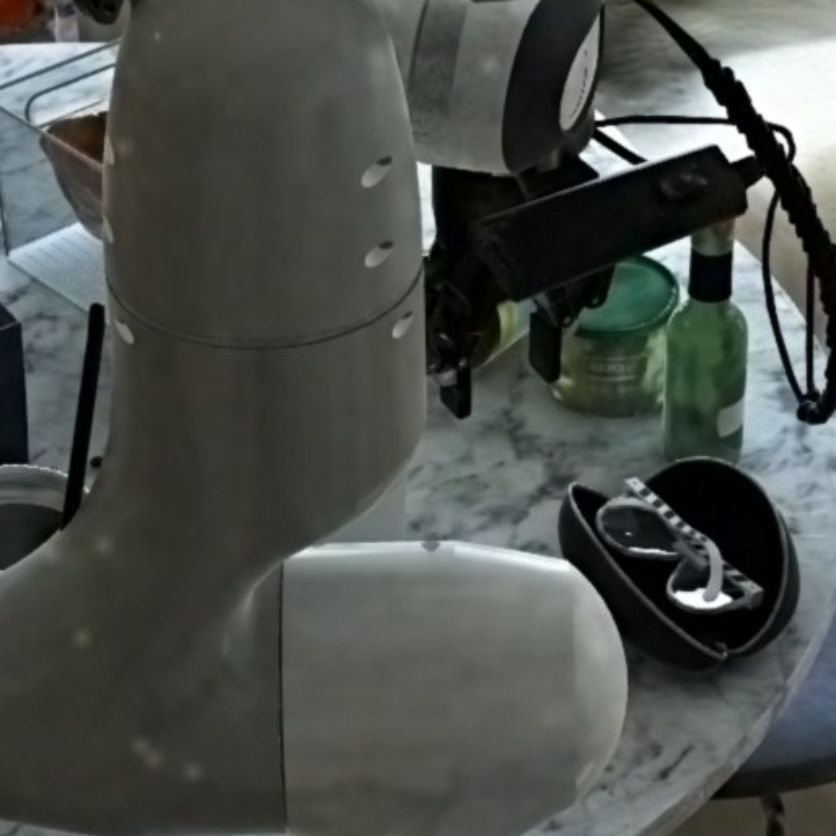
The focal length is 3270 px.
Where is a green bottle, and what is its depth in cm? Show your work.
Location: (701, 391)
Edges: (665, 345), (747, 348)
Apparent size = sqrt((747 - 665)^2 + (348 - 345)^2) = 82 px
Real size ≈ 4.9 cm
Depth = focal length * real size / apparent size = 3270 * 4.9 / 82 = 195.4 cm
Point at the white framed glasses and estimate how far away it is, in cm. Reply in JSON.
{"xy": [657, 525], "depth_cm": 190.4}
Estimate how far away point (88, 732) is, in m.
1.182
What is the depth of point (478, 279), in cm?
169.1
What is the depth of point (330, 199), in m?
1.071
